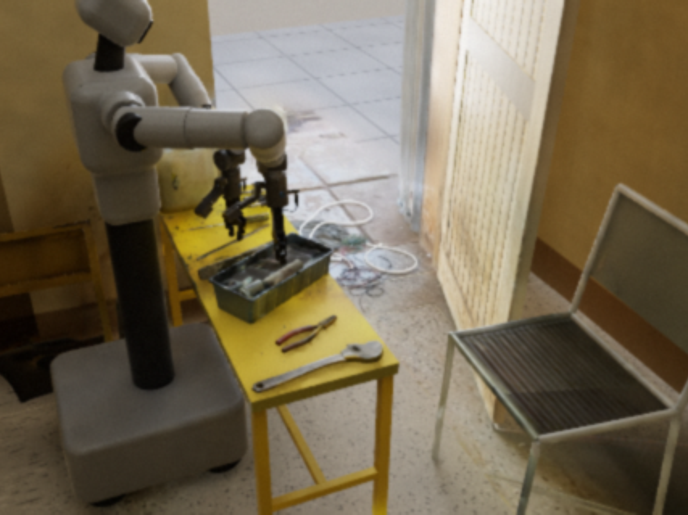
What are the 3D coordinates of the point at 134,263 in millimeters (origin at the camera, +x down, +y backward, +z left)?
(15, -2029, 557)

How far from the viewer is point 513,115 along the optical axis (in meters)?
2.228

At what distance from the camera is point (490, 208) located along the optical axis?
97.12 inches

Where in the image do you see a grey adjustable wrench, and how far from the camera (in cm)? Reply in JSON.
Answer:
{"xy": [376, 351], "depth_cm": 188.9}

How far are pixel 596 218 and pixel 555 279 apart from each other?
1.310 ft

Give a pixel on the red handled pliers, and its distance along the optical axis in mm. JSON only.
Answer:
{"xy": [327, 324], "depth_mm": 2000}

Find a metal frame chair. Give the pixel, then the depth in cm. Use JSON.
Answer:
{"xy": [658, 276], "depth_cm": 195.5}

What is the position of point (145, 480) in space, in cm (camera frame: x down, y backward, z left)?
(63.5, -217.3, 56.4)

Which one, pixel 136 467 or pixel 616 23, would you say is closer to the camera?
pixel 136 467

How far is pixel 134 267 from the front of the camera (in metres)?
2.036

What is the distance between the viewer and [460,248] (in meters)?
2.876

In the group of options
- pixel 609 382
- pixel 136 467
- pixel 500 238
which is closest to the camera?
pixel 609 382

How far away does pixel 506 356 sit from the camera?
81.68 inches

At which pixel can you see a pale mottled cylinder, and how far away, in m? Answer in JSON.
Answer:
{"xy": [266, 282], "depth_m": 2.008}

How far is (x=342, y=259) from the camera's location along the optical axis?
3.419 metres

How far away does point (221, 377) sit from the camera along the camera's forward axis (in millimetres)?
2304

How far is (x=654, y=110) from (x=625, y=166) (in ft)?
0.777

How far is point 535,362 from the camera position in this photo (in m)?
2.059

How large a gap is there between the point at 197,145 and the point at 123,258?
532mm

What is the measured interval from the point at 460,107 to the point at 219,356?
1.244m

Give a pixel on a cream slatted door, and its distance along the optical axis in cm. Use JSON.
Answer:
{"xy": [484, 213], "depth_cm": 254.1}

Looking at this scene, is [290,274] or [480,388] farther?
[480,388]
